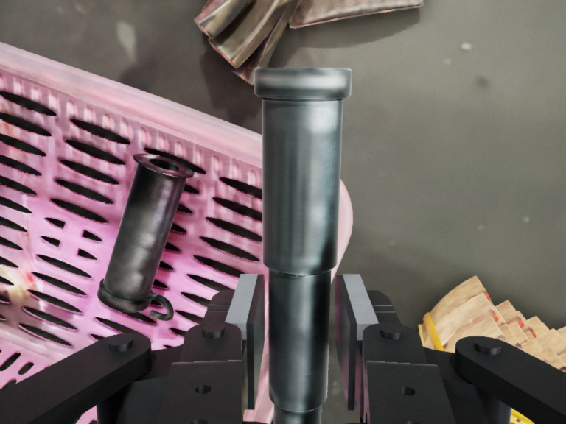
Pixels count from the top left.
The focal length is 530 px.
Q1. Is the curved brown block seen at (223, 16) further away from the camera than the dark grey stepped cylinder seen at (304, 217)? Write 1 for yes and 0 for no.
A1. 1

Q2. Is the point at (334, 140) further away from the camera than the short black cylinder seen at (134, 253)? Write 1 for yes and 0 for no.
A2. 0

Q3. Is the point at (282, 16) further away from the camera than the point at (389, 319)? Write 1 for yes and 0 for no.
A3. 1

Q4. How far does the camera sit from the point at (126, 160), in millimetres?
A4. 293

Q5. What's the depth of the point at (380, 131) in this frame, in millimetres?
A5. 276

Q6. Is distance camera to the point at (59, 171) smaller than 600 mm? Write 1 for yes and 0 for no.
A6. 1

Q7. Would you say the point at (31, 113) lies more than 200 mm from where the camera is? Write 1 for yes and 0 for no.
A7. 1

